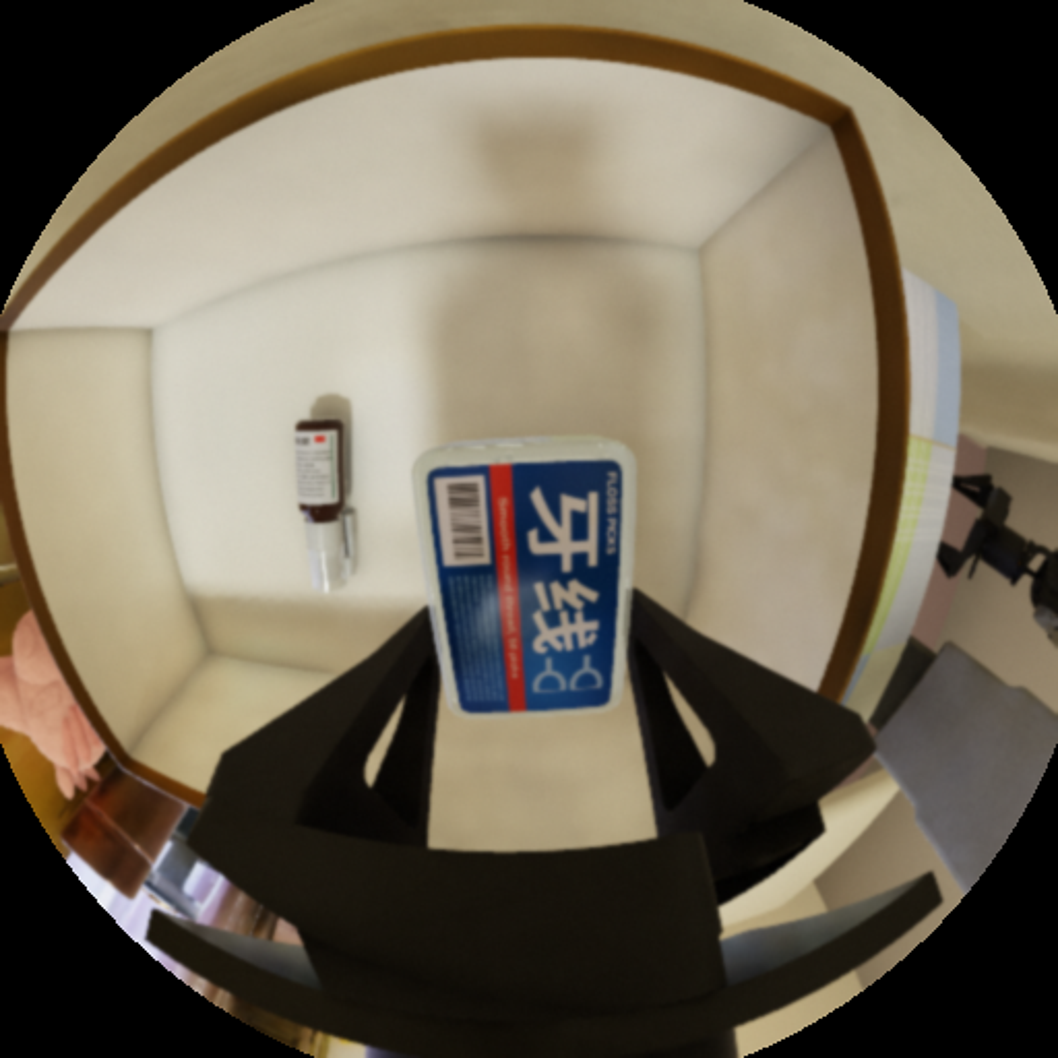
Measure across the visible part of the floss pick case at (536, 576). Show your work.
True size: about 5.4 cm
Edges: (425, 581), (631, 572)
Apparent size = sqrt((631 - 425)^2 + (581 - 572)^2) = 206 px
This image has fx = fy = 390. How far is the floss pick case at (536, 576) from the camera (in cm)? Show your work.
Distance = focal length * true size / apparent size = 390 * 5.4 / 206 = 10.2 cm
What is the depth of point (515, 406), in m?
0.18
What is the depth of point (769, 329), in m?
0.11
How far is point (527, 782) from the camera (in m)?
0.16
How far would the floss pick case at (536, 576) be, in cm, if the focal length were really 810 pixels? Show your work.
Distance = focal length * true size / apparent size = 810 * 5.4 / 206 = 21.2 cm
